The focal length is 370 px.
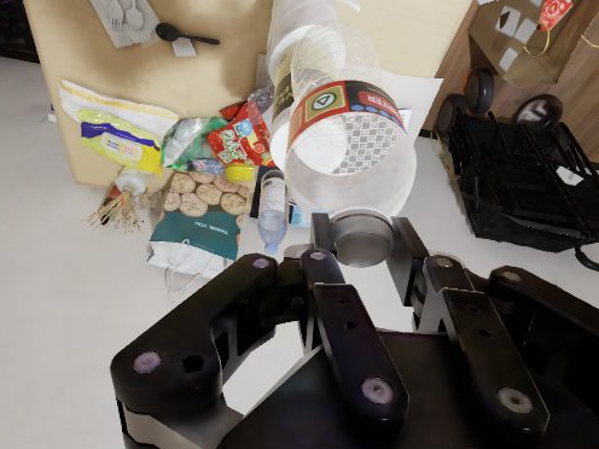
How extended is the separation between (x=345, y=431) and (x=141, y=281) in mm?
980

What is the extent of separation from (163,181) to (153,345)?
107.4 cm

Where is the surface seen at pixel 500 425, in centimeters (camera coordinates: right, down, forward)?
(3.4, 3.5, 6.9)

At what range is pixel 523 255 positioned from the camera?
137.1cm

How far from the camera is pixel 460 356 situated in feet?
0.278

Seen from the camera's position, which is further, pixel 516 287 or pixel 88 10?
pixel 88 10

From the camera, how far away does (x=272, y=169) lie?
1037 mm

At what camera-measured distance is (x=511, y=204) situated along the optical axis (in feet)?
3.901

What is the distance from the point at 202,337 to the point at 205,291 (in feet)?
0.058

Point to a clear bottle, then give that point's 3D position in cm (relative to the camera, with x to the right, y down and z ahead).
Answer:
(327, 146), at (1.1, -3.6, 16.9)

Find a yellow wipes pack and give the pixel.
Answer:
(126, 150)

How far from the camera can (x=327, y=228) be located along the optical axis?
0.488ft

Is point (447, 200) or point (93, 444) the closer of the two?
point (93, 444)

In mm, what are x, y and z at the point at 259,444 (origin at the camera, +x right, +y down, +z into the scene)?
(-8, 39, 67)

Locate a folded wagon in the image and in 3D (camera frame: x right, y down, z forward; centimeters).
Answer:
(504, 211), at (60.3, -4.3, 117.0)

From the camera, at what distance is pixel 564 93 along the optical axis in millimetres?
1704

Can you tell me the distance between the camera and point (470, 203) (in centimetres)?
134.4

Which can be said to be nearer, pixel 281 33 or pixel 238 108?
pixel 281 33

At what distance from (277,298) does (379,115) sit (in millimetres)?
105

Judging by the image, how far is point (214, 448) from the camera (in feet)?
0.236
